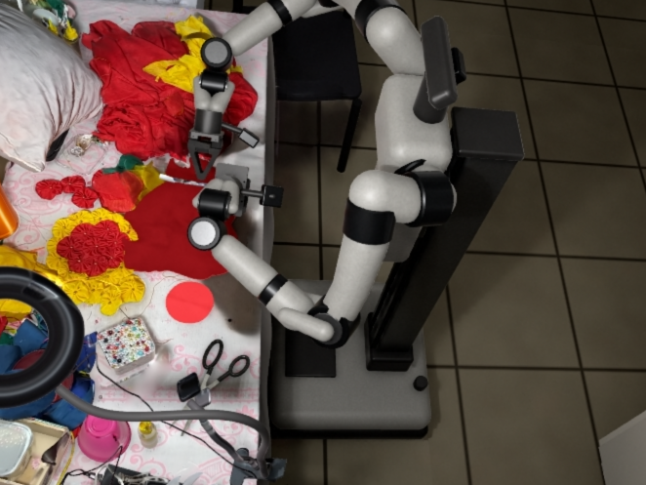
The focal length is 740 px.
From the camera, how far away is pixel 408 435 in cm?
220.0

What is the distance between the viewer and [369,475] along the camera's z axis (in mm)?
2228

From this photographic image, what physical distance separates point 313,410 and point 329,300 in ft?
2.911

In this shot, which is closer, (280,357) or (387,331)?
(387,331)

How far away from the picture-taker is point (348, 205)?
121.0 cm

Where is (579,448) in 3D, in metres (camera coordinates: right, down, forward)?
(0.835, 0.671, 2.351)

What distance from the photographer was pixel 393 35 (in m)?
1.305

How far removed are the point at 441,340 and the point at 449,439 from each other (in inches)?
13.46

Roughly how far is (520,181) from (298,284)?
1.106 metres

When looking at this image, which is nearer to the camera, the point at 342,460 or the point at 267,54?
the point at 267,54

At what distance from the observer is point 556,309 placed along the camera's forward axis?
2.608m

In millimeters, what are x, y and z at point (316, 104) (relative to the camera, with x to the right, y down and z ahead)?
(-24, -551, 2957)

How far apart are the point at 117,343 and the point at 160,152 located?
50.6 centimetres

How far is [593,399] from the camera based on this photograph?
244.6cm

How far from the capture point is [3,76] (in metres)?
1.532

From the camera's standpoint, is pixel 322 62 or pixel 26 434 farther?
pixel 322 62

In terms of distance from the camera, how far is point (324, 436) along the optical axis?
2.175 metres
